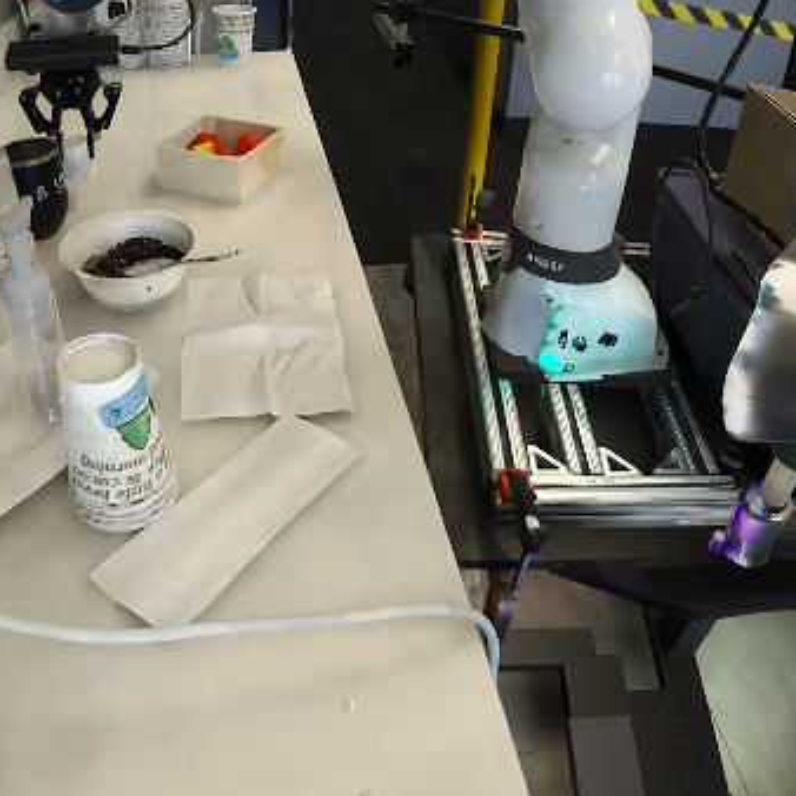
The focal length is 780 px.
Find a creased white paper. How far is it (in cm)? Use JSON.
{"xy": [227, 354], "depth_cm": 75.0}
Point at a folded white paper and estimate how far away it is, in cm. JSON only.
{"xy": [206, 547], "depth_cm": 55.3}
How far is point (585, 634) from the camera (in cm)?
131.8
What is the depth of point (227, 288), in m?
0.843
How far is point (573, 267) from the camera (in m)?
0.776
